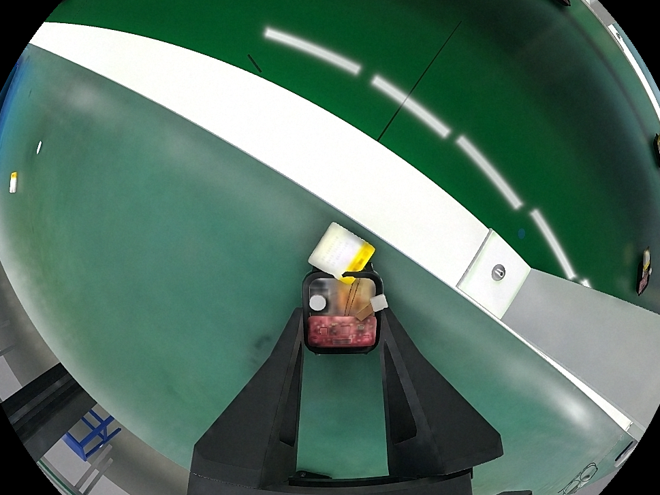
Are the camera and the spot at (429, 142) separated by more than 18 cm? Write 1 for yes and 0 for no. 0
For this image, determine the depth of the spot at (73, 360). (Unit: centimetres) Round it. Approx. 14 cm
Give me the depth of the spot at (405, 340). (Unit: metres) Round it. Approx. 0.09 m
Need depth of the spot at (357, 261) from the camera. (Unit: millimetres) Approx. 108 mm
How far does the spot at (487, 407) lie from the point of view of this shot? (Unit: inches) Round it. Approx. 6 in
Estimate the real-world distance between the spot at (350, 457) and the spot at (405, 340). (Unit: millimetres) Approx. 146 mm
